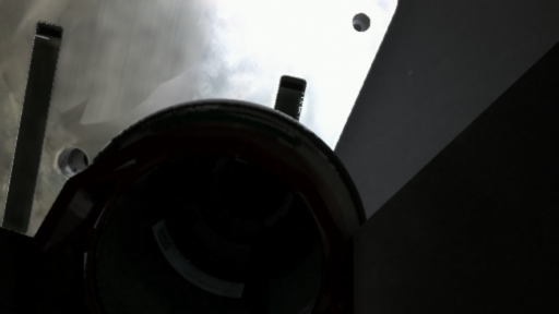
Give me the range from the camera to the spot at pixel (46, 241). Approx. 6.1 centimetres
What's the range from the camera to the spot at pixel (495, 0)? Approx. 21.1 centimetres
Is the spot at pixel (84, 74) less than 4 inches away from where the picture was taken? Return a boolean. False
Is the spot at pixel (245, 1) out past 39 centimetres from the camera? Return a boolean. False
